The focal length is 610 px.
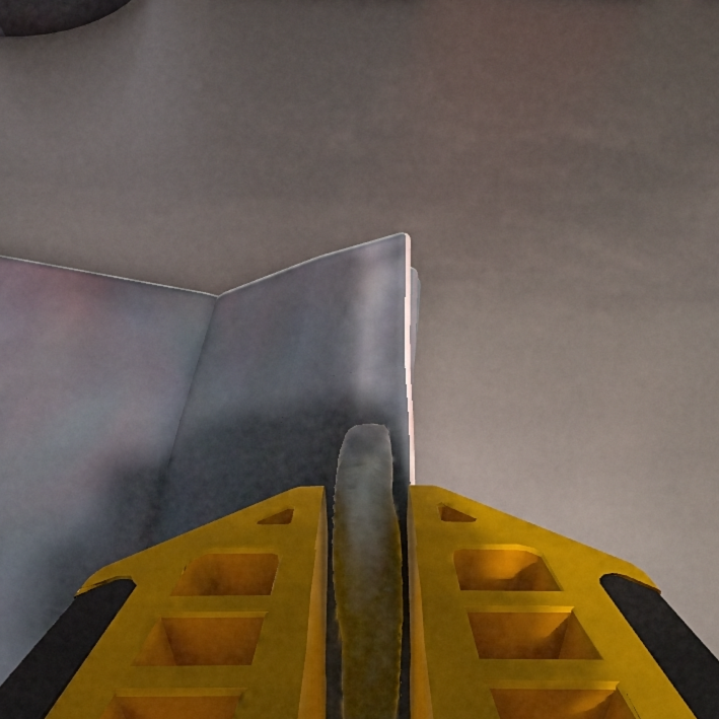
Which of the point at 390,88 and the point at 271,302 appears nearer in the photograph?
the point at 271,302

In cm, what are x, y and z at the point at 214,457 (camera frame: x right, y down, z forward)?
(-3.3, 2.3, 13.9)

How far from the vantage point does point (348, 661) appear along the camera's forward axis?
84mm

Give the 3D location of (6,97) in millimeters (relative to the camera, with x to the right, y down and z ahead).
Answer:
(-118, -87, 203)

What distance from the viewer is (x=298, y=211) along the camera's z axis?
197 millimetres

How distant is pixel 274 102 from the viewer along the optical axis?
0.22 meters

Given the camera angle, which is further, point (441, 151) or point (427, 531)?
point (441, 151)

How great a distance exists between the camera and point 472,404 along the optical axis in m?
0.17

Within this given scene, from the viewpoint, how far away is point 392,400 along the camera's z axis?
0.11m

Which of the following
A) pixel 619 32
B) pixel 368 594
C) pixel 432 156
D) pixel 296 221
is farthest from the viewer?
pixel 619 32

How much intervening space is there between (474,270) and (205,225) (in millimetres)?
86

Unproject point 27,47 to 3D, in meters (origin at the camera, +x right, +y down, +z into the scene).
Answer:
(-0.117, -0.110, 0.215)

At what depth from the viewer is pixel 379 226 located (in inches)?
7.80

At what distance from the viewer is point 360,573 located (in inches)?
3.33

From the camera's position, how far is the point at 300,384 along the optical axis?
129 mm

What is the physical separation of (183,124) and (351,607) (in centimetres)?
17.9

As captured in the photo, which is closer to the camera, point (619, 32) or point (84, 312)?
point (84, 312)

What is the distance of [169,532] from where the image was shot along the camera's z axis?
0.14 metres

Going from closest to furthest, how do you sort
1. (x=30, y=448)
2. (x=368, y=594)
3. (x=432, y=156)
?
(x=368, y=594), (x=30, y=448), (x=432, y=156)

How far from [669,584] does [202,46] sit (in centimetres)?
23.4

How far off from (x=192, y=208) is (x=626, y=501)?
0.15 m

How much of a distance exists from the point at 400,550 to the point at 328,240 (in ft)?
0.40

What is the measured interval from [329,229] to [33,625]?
133 millimetres
